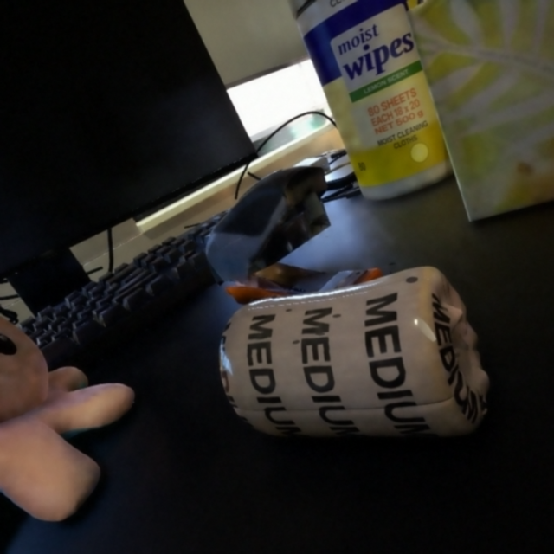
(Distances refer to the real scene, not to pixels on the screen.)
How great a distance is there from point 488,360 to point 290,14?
1324mm

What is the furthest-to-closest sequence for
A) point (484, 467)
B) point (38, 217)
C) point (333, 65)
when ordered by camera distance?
point (38, 217) > point (333, 65) > point (484, 467)

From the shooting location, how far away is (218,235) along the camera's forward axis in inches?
10.48

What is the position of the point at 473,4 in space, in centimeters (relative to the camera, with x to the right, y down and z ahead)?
(10.0, -13.9, 21.0)

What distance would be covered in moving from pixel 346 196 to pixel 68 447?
0.381 metres

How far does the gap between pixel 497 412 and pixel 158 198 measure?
0.398 metres

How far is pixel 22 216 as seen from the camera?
379 millimetres

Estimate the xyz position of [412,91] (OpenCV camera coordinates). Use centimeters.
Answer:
(11.5, -15.8, 34.9)

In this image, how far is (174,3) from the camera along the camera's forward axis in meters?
0.467

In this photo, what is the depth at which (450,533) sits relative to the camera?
0.333 feet

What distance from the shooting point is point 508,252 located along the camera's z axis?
0.211 m

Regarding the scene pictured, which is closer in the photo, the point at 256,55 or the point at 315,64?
the point at 315,64

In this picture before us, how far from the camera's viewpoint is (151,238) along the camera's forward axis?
0.883m

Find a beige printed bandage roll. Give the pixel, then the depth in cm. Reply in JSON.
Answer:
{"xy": [397, 369], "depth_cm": 10.9}

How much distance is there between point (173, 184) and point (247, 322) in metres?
0.351

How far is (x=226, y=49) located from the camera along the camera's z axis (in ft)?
3.485

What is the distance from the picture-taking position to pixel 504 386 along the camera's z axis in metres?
0.135

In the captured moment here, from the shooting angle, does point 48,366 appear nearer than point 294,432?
No
